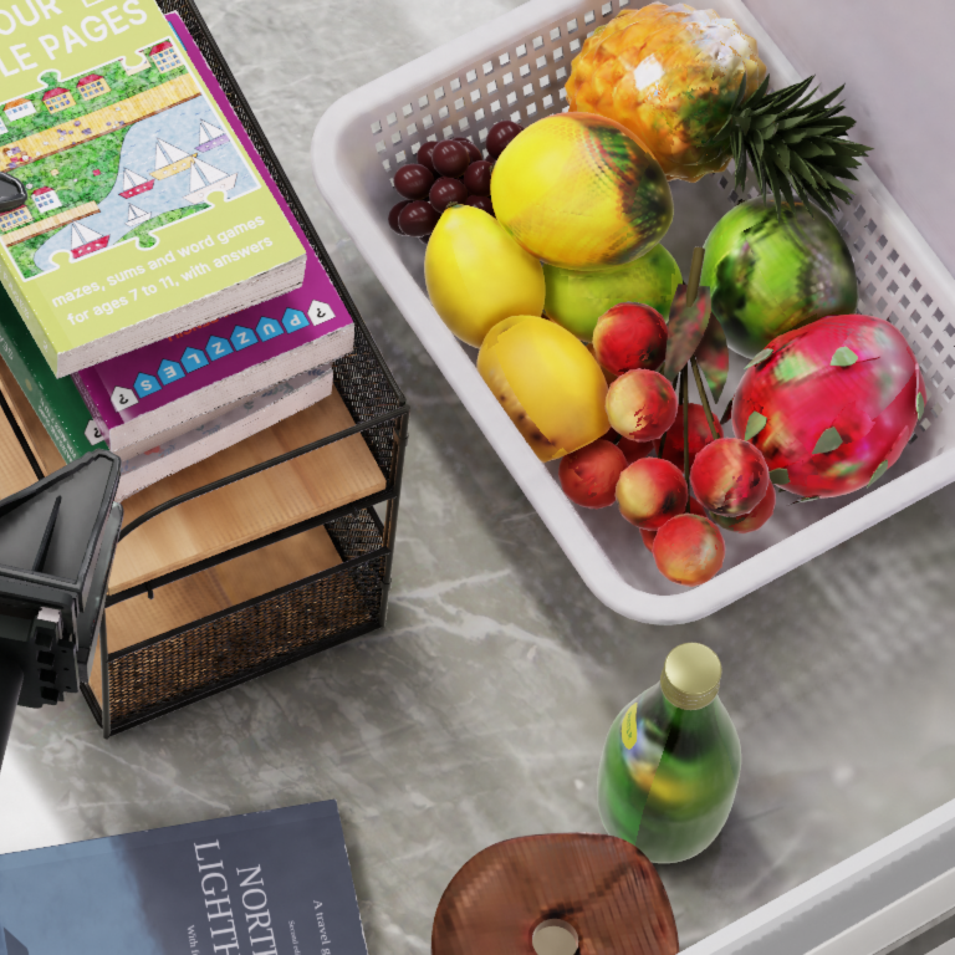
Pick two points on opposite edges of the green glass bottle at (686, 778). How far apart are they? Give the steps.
Actual span ≈ 7.0 cm
Edge pixels: (600, 757), (735, 791)
Apparent span = sqrt((735 - 600)^2 + (791 - 757)^2) = 139 px
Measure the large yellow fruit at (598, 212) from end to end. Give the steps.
Actual span ≈ 9.2 cm
Edge pixels: (519, 133), (642, 256)
Apparent span = sqrt((642 - 519)^2 + (256 - 133)^2) = 174 px
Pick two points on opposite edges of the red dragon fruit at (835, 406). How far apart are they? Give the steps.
Actual span ≈ 9.1 cm
Edge pixels: (776, 337), (888, 468)
Apparent span = sqrt((888 - 776)^2 + (468 - 337)^2) = 172 px
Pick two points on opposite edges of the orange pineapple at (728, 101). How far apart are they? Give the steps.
Actual span ≈ 8.1 cm
Edge pixels: (683, 180), (758, 50)
Apparent span = sqrt((758 - 683)^2 + (180 - 50)^2) = 150 px
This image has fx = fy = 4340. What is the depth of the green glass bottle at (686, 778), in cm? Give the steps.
Distance = focal length * actual span / apparent span = 4340 * 7.0 / 139 = 218.6 cm
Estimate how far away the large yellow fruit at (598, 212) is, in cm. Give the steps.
Distance = focal length * actual span / apparent span = 4340 * 9.2 / 174 = 229.5 cm
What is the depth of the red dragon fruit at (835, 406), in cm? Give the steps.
Distance = focal length * actual span / apparent span = 4340 * 9.1 / 172 = 229.6 cm
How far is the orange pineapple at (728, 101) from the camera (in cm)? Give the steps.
Distance = focal length * actual span / apparent span = 4340 * 8.1 / 150 = 234.4 cm
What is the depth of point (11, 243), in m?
2.016
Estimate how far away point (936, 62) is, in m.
2.158
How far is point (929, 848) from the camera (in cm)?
133.2
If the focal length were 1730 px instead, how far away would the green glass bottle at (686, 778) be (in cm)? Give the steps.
Distance = focal length * actual span / apparent span = 1730 * 7.0 / 139 = 87.1 cm
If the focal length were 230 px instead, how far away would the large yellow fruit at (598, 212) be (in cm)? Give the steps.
Distance = focal length * actual span / apparent span = 230 * 9.2 / 174 = 12.2 cm
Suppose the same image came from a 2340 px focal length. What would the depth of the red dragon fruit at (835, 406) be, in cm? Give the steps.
Distance = focal length * actual span / apparent span = 2340 * 9.1 / 172 = 123.8 cm
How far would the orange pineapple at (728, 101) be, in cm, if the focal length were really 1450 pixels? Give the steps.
Distance = focal length * actual span / apparent span = 1450 * 8.1 / 150 = 78.3 cm
